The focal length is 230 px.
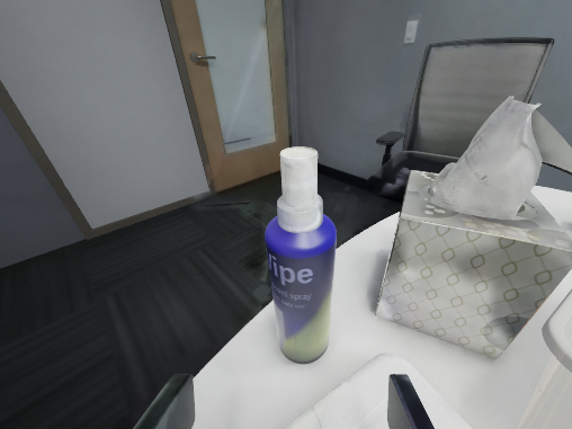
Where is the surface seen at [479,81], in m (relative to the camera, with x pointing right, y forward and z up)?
(0.931, 0.989, 0.636)

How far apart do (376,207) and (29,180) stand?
2.140 metres

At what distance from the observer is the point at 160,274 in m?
1.360

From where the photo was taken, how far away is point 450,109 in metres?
1.068

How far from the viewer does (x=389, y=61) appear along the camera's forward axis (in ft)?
4.894

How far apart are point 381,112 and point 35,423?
2.240m

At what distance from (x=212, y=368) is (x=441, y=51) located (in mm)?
1513

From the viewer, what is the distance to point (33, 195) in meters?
1.470

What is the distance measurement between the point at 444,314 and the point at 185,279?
1.317 m

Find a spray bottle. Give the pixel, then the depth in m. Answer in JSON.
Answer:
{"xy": [306, 339], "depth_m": 0.189}

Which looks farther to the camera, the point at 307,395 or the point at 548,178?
the point at 548,178

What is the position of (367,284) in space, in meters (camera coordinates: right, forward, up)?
(0.106, 0.281, -0.088)

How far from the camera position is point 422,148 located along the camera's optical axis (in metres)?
1.186

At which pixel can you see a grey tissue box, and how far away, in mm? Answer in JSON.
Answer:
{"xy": [463, 283], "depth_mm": 173}

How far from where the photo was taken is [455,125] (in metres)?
1.065

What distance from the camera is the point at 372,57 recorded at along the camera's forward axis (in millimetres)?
1570

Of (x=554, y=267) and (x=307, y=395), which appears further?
(x=307, y=395)

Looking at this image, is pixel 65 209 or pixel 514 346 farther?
pixel 65 209

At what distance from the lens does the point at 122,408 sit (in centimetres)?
84.4
